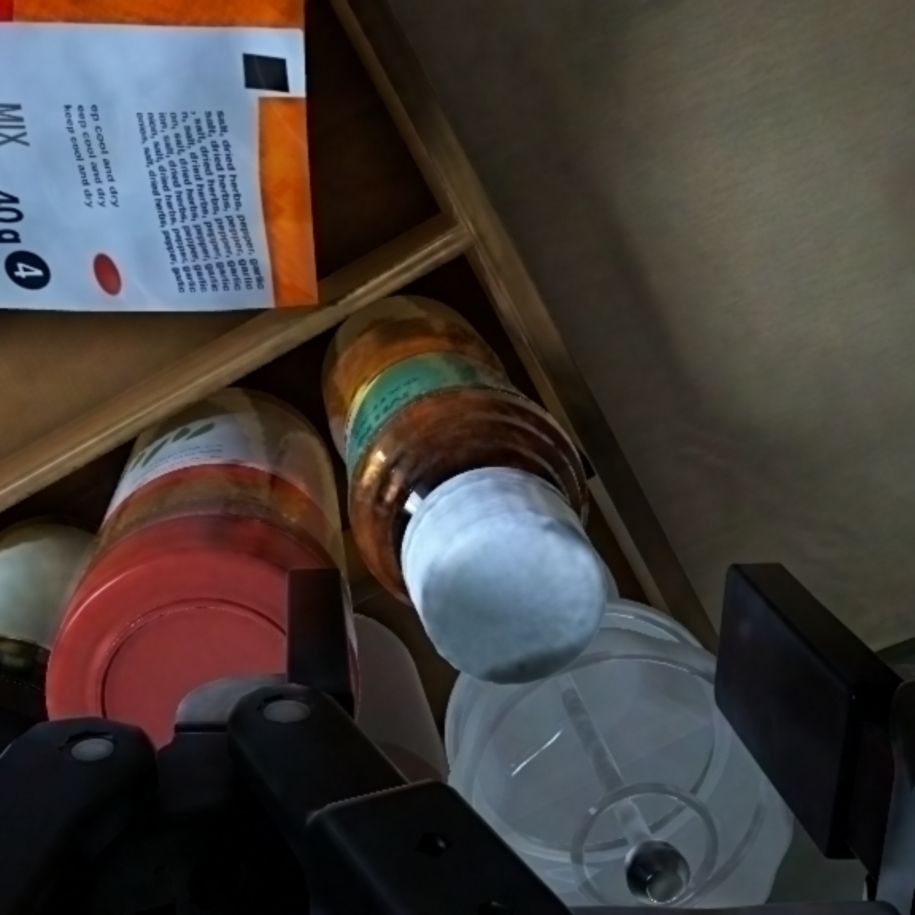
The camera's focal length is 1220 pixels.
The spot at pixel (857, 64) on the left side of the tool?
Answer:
no
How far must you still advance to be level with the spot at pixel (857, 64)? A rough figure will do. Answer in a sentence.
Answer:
The fingertips would draw even with the spot at pixel (857, 64) after a forward move of 0.17 m.
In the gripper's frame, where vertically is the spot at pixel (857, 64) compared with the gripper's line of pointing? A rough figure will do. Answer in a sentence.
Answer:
The vertical component of the spot at pixel (857, 64)'s offset from the gripper axis, in the wrist image, is 0.08 m up.
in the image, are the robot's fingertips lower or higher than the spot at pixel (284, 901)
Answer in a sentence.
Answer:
The robot's fingertips are higher in the image.
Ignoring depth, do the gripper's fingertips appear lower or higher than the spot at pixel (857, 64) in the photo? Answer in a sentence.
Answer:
The gripper's fingertips are lower in the photo.
